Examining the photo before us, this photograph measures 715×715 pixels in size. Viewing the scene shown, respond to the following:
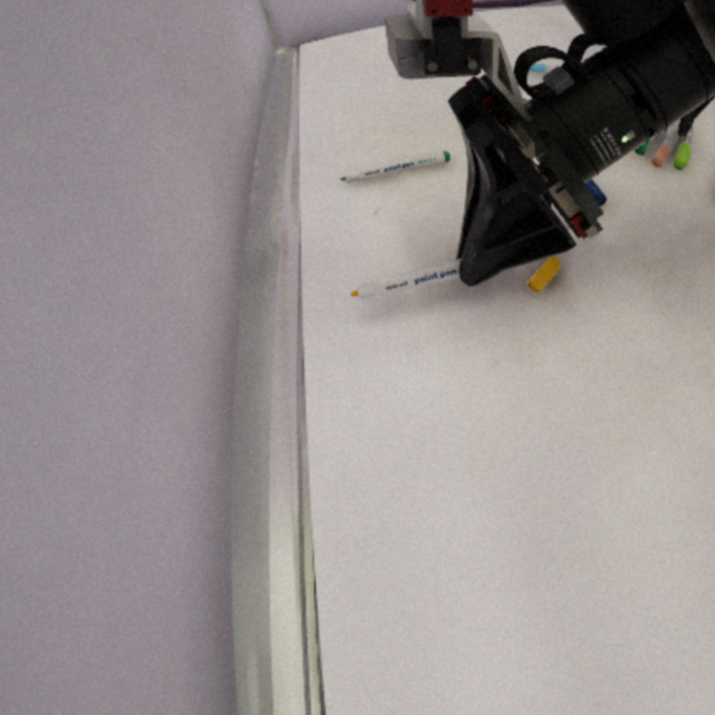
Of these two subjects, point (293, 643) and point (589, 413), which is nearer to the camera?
point (293, 643)

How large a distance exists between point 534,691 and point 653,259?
12.58 inches

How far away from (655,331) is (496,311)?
119 millimetres

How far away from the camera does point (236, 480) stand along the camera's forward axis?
31.3cm

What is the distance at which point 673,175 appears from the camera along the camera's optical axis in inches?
14.79

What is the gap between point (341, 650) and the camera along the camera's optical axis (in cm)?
22.8

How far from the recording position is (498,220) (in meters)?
0.270

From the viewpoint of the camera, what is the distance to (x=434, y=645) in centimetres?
22.1

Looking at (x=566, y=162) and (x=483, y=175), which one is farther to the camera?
(x=483, y=175)

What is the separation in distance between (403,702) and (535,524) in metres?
0.123

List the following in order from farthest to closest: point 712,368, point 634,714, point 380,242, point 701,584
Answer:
1. point 380,242
2. point 712,368
3. point 701,584
4. point 634,714

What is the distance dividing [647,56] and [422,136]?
0.324 metres

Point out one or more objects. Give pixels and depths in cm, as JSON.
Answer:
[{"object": "white paint pen", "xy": [373, 287], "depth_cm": 32.0}]

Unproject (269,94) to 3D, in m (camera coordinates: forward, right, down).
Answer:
(0.662, -0.138, -0.413)

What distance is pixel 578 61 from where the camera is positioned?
19.4 cm

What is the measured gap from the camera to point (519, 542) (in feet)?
0.795

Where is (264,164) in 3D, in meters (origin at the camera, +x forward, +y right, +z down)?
(0.534, -0.112, -0.232)

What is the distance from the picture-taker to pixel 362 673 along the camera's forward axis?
0.718ft
